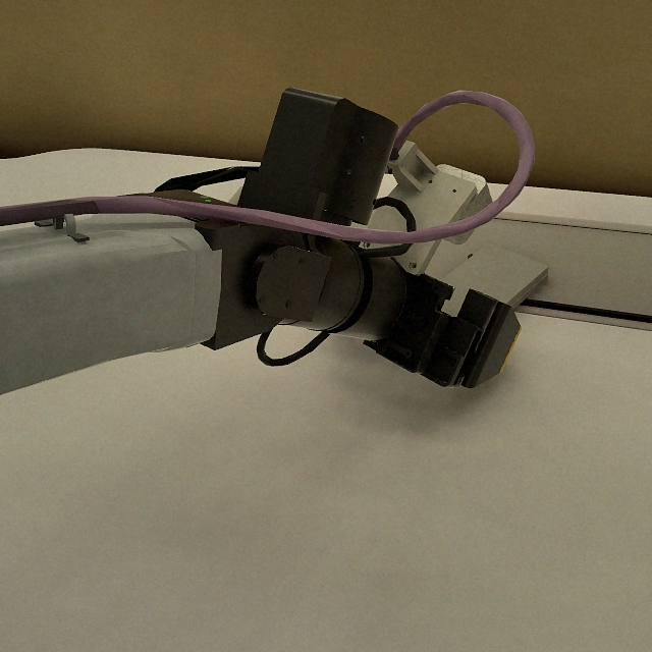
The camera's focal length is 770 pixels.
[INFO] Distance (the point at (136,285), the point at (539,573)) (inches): 10.9
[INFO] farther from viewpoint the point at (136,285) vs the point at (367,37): point at (367,37)
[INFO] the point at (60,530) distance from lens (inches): 19.5
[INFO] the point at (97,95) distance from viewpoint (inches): 35.3
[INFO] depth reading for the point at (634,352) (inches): 21.7
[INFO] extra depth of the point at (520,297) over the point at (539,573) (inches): 6.6
